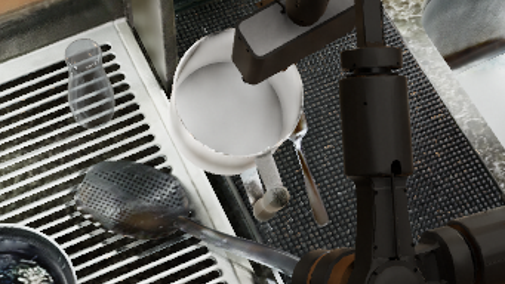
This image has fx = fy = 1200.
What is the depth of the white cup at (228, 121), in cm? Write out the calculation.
Real size ≈ 14.4 cm
Endpoints: (167, 112), (292, 131)
Size in pixels = √((292 − 167)² + (131 − 112)²) = 126 px
Depth = focal length × real size / size in pixels = 1200 × 14.4 / 126 = 137.1 cm
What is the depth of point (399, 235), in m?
1.05
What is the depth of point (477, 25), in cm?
185.2
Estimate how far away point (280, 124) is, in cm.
144.7
